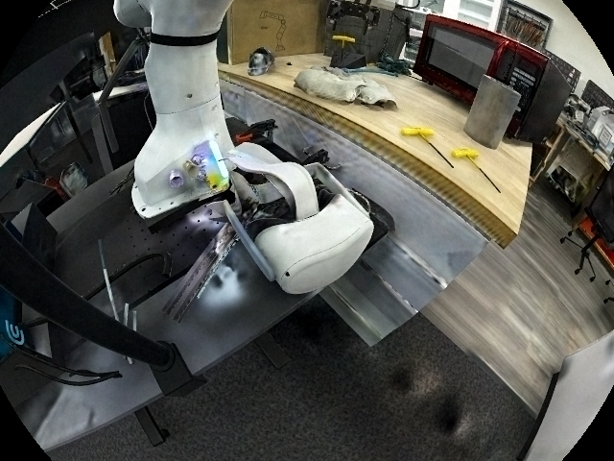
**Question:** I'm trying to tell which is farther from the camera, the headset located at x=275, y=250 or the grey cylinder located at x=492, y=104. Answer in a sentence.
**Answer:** The grey cylinder is further.

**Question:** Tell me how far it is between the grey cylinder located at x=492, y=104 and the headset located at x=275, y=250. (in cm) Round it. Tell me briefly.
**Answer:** Around 53cm, point to point.

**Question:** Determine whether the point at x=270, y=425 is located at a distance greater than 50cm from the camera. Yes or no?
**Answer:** yes

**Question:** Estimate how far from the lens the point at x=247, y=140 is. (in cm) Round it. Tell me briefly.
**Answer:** Somewhere near 54cm.

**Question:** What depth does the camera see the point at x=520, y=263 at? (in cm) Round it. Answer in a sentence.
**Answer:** I'd say 123cm.

